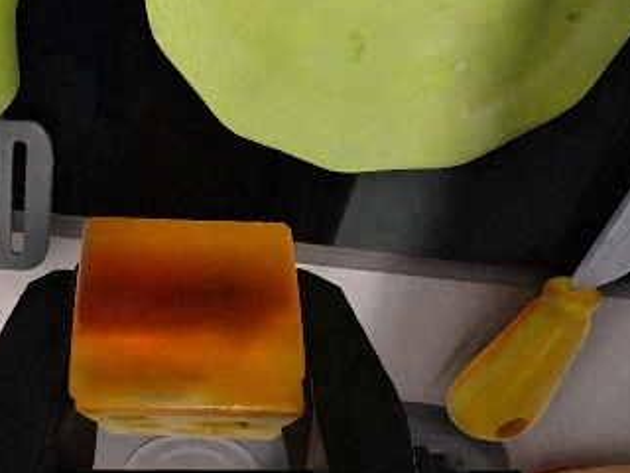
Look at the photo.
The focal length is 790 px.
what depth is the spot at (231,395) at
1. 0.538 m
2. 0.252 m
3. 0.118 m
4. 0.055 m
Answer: 3
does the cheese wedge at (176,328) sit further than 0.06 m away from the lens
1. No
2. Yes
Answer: 2
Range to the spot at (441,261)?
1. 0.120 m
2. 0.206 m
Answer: 2
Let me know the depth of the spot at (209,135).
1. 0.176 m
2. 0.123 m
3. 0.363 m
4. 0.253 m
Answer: 1
